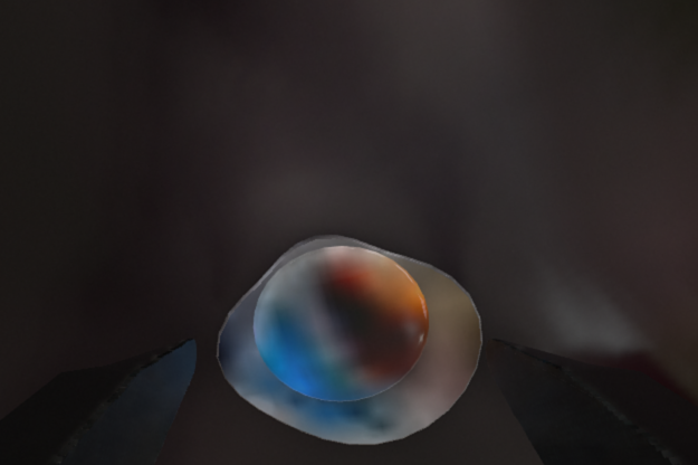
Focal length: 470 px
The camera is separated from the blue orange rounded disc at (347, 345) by 12 centimetres.
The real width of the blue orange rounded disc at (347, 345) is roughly 7 centimetres.
